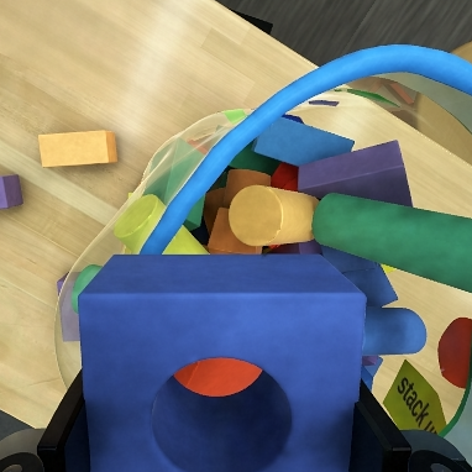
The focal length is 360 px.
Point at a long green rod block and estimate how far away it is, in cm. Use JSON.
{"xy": [403, 235], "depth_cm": 20.3}
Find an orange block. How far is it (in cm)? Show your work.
Location: (103, 150)
Endpoints: (39, 151), (116, 145)
Span in the image = sqrt((116 - 39)^2 + (151 - 145)^2) = 77 px
Real span: about 8.3 cm
Depth = focal length * real span / span in the image = 360 * 8.3 / 77 = 38.8 cm
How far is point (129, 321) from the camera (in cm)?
9.2
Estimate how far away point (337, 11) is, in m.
1.34
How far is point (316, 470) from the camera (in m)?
0.10
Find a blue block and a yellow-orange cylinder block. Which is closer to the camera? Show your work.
Blue block: pixel (232, 313), depth: about 9.2 cm
Yellow-orange cylinder block: pixel (277, 225), depth: about 21.5 cm
Comparison: 9.2 < 21.5
Closer to the camera: blue block
